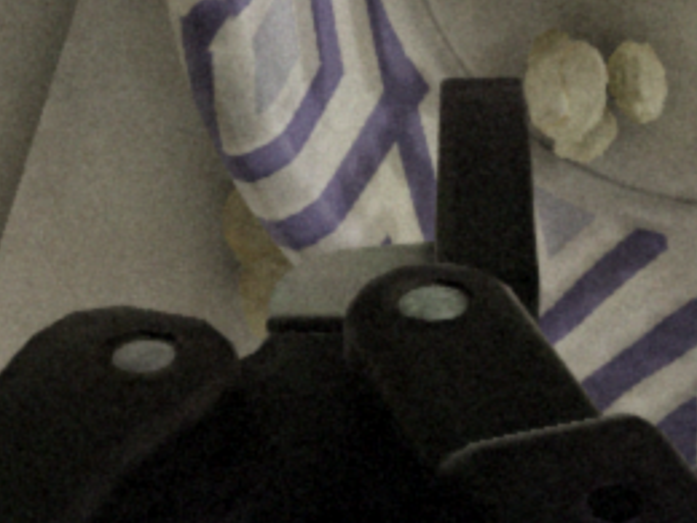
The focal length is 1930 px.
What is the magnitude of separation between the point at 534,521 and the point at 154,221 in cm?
20.0

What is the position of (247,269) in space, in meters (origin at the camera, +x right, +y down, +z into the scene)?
(-0.015, 0.001, 0.286)

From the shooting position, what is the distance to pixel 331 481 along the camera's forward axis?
123 mm

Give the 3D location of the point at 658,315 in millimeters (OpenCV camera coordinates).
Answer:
(44, 8, 275)

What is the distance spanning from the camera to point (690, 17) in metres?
0.27

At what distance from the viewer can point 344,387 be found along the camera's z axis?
12.8 centimetres

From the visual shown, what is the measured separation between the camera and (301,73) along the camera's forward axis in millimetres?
249

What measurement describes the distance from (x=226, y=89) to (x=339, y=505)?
123 millimetres

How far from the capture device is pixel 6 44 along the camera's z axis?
0.925ft

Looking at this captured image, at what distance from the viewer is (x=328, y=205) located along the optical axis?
0.820 feet

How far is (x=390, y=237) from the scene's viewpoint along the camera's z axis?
0.26 m

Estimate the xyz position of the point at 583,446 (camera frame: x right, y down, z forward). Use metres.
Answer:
(0.013, 0.010, 0.103)

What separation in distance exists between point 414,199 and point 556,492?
165mm

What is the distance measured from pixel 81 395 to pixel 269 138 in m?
0.13

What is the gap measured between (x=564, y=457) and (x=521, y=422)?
10 mm

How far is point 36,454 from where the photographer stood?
0.11 m

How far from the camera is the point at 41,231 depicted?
0.29 m
